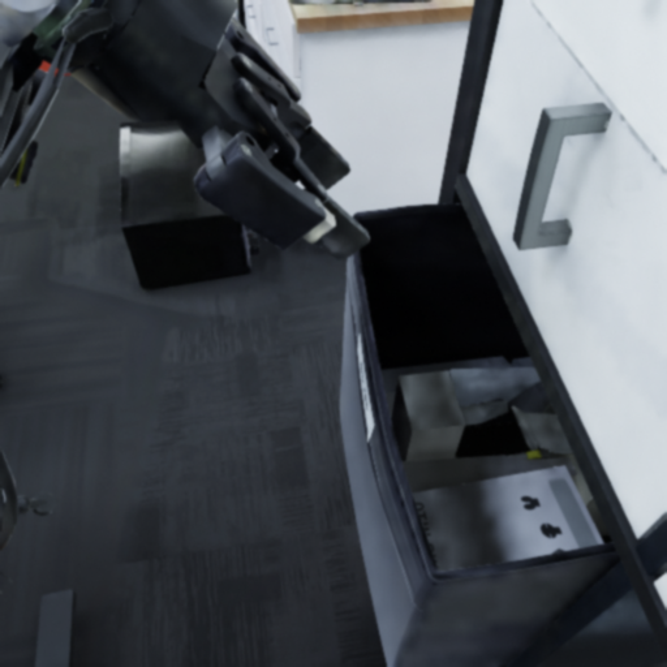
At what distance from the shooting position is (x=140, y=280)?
2.089 metres

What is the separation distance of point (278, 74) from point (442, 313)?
1.258ft

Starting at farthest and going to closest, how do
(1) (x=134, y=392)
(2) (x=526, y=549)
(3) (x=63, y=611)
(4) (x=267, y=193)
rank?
(1) (x=134, y=392) > (3) (x=63, y=611) > (2) (x=526, y=549) > (4) (x=267, y=193)

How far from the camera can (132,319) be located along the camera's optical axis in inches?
81.09

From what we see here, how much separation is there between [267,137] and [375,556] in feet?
1.358

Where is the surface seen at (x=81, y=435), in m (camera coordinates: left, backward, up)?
(0.714, -1.792, -0.290)

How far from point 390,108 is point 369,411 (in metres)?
1.567

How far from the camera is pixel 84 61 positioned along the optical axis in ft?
0.827

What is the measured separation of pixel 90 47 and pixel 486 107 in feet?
1.087

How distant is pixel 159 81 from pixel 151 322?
6.139 ft

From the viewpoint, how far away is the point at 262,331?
2040 mm

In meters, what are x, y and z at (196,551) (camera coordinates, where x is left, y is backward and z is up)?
(0.346, -1.594, -0.550)

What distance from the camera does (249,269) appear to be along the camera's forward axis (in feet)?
7.132

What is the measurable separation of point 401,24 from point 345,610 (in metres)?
1.472

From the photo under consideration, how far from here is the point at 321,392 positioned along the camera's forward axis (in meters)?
1.901

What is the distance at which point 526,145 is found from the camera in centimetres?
42.9

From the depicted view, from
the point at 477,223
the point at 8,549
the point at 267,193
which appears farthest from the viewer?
the point at 8,549

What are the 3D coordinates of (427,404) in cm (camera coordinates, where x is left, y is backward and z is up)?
(-9.5, -63.5, -7.1)

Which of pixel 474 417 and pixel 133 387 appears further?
pixel 133 387

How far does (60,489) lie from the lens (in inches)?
66.58

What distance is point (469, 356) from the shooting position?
760 mm

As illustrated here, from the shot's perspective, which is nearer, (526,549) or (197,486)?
(526,549)
